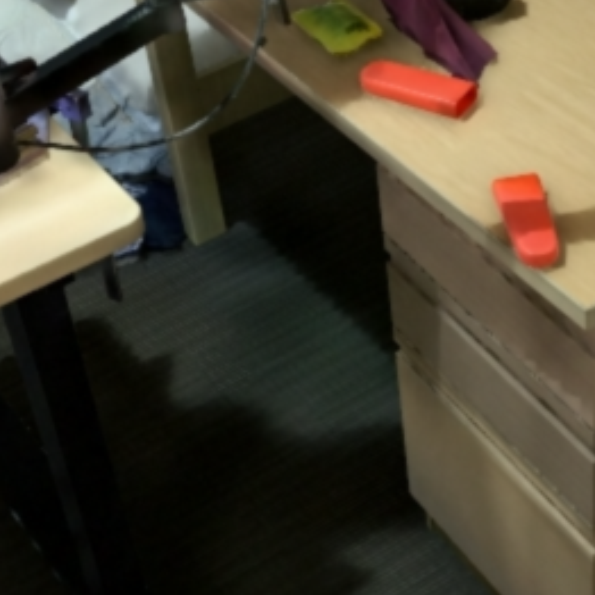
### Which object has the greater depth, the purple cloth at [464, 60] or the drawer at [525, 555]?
The drawer

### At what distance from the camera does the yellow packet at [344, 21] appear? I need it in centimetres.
About 170 cm

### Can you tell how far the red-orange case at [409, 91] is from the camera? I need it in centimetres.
About 159 cm

